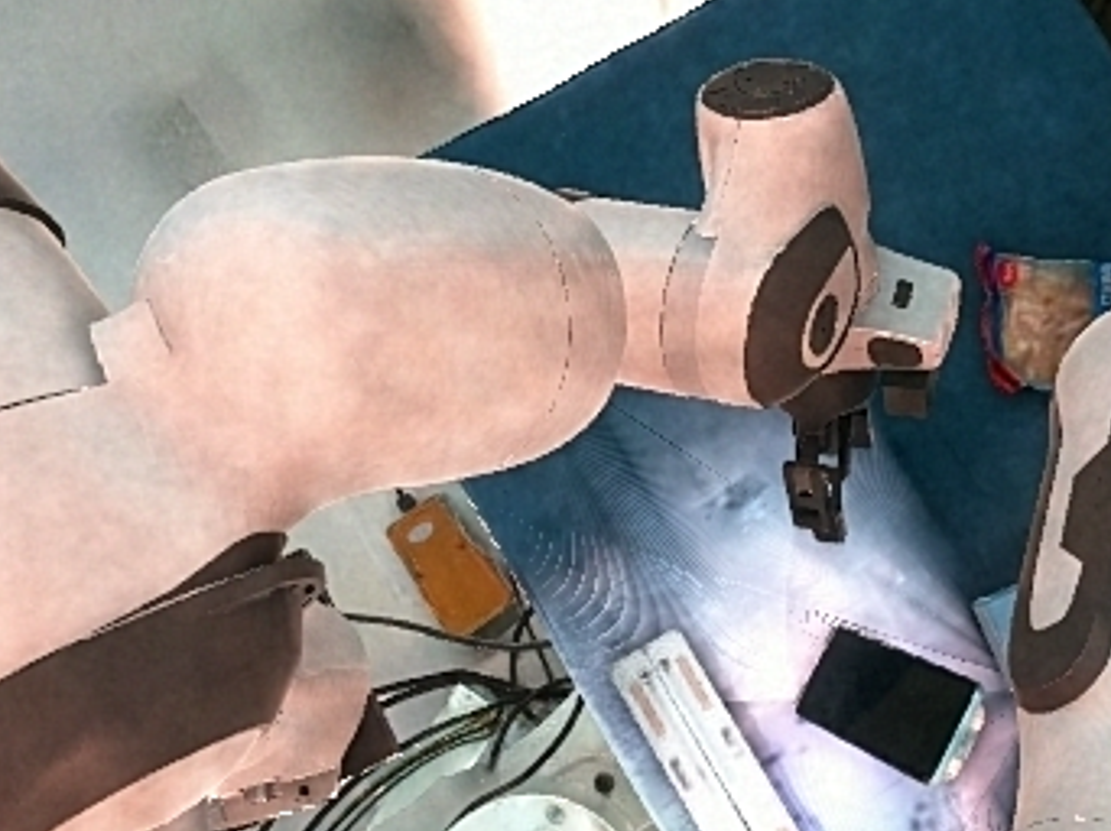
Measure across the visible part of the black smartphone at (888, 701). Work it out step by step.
True span ≈ 7.4 cm
Endpoints: (864, 751), (912, 654)
Span in pixels = √((912 - 864)² + (751 - 654)²) = 108 px
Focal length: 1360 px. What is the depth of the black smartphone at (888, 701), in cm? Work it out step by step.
Depth = focal length × true span / span in pixels = 1360 × 7.4 / 108 = 93.2 cm
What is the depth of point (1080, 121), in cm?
106.5
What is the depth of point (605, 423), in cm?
104.3
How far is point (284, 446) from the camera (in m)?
0.385
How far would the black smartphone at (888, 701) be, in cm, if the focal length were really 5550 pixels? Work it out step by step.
Depth = focal length × true span / span in pixels = 5550 × 7.4 / 108 = 380.3 cm
